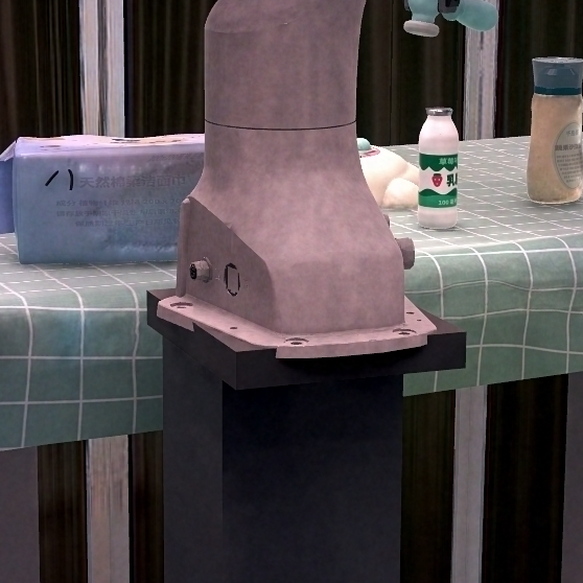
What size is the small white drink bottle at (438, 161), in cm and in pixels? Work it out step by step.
Actual span ≈ 11.4 cm
Endpoints: (437, 228), (439, 107)
Span in the image = sqrt((439 - 437)^2 + (228 - 107)^2) = 121 px
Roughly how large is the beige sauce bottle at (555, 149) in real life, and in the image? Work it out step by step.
Actual span ≈ 11.0 cm
Endpoints: (555, 95), (555, 203)
Span in the image = 203 - 95 = 108 px
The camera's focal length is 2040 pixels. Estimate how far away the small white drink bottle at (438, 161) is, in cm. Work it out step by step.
Distance = focal length * actual span / span in the image = 2040 * 11.4 / 121 = 192.2 cm
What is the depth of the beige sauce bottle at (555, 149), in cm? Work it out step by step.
Distance = focal length * actual span / span in the image = 2040 * 11.0 / 108 = 207.8 cm
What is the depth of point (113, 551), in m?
2.768
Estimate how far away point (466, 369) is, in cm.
180.9
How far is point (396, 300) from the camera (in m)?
1.416
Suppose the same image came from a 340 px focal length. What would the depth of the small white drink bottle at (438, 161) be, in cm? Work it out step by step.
Distance = focal length * actual span / span in the image = 340 * 11.4 / 121 = 32.0 cm
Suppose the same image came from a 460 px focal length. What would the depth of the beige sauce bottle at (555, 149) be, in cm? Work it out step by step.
Distance = focal length * actual span / span in the image = 460 * 11.0 / 108 = 46.9 cm
